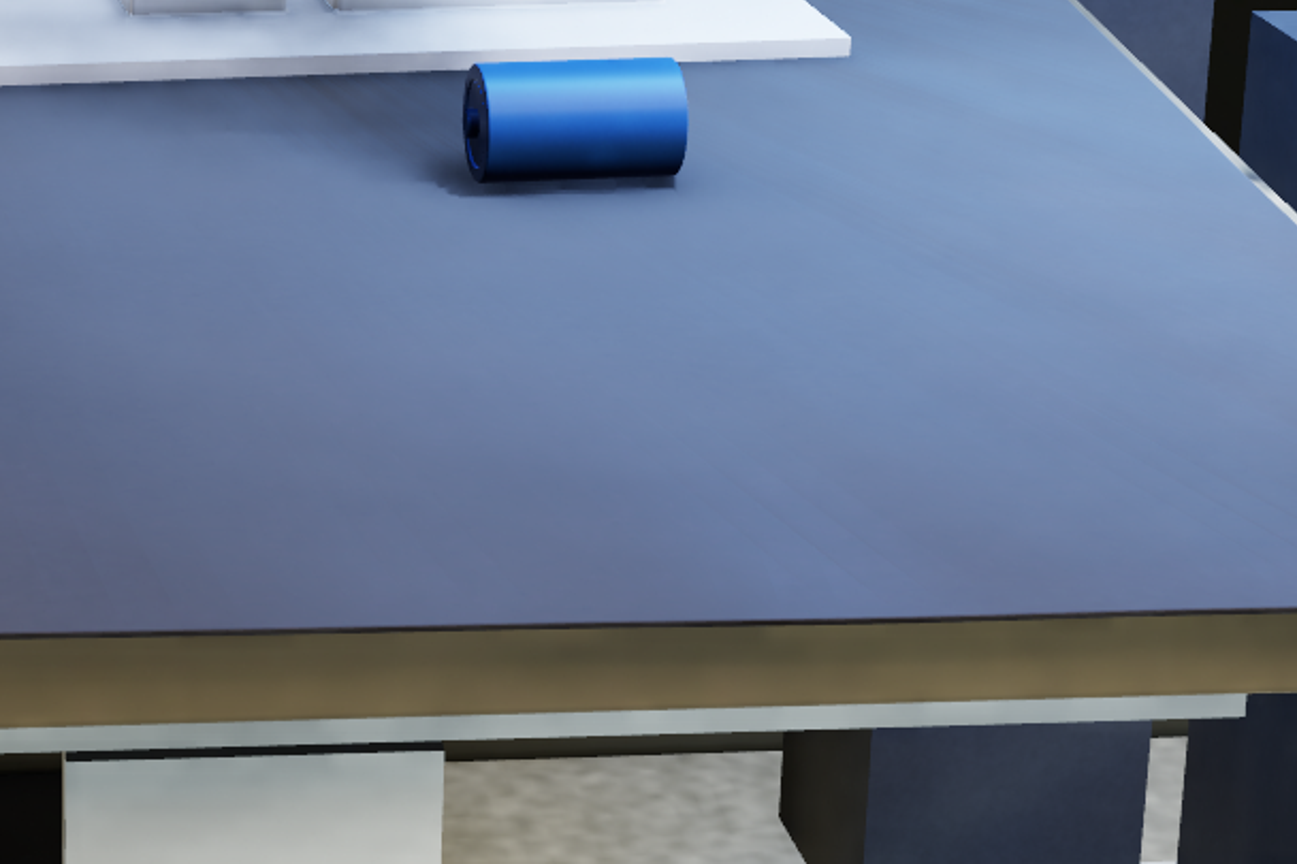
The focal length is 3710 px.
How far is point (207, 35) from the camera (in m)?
1.15
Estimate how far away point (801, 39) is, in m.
1.18
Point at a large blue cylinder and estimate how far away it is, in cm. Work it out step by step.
Position in the image: (549, 144)
Opposite edges: (462, 123), (688, 116)
Span in pixels = sqrt((688 - 462)^2 + (123 - 116)^2) = 226 px
Physical span ≈ 6.3 cm
Distance from the camera = focal length * physical span / span in pixels = 3710 * 6.3 / 226 = 103.4 cm
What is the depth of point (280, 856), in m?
0.79
